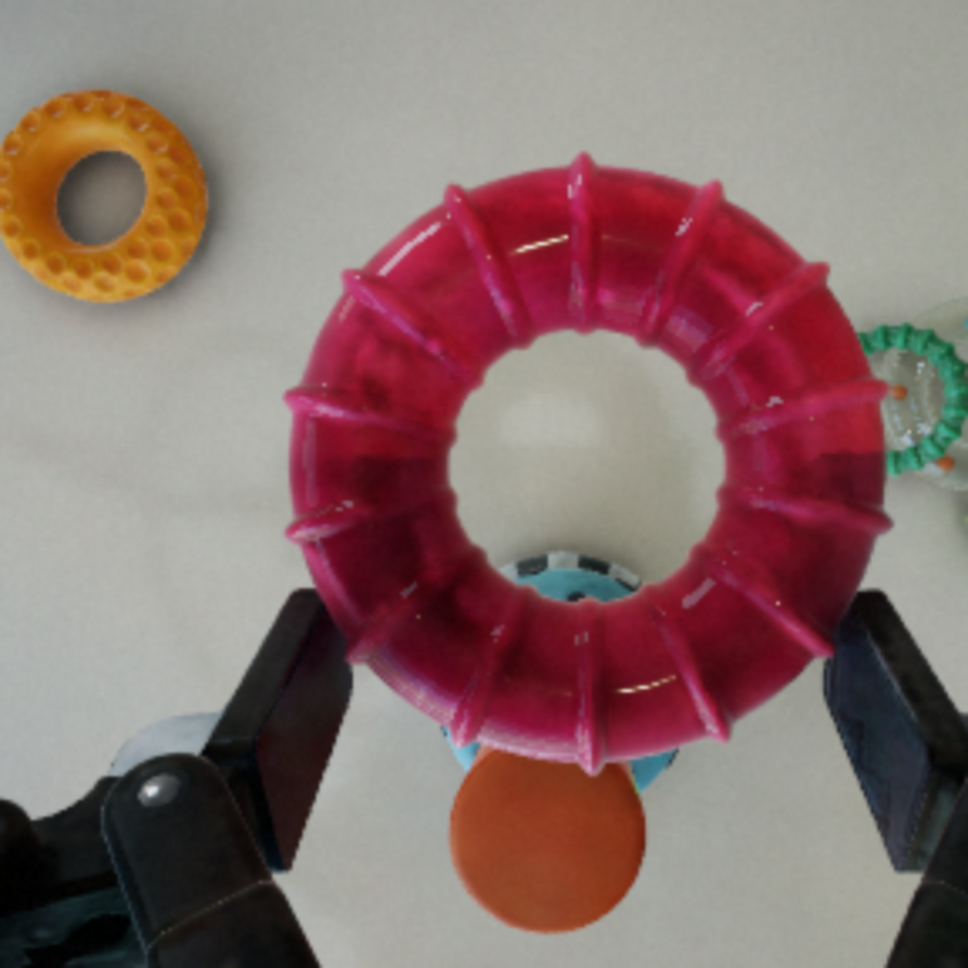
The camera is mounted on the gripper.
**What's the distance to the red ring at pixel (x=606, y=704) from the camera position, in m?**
0.114 meters

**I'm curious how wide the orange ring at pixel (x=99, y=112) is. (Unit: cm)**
8.7 centimeters

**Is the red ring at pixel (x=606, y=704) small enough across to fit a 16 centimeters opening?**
yep

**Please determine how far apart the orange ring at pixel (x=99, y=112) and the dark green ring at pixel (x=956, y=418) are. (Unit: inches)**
14.7 inches

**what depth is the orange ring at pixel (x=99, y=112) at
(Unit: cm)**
33.2 centimeters

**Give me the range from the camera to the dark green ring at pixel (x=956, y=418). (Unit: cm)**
31.9 centimeters

